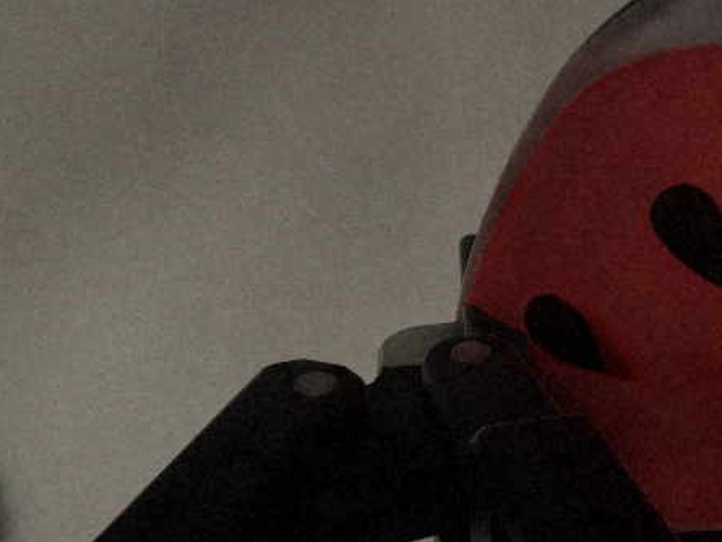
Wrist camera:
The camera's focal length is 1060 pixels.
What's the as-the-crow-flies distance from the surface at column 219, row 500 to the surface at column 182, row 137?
16.2 centimeters
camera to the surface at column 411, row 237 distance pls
25.9 centimeters
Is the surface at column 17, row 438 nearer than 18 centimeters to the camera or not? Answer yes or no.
no
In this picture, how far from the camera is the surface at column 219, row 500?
10.1 centimeters
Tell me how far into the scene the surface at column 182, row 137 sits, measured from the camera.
25.2 centimeters
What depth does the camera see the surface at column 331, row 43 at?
24.1 centimeters
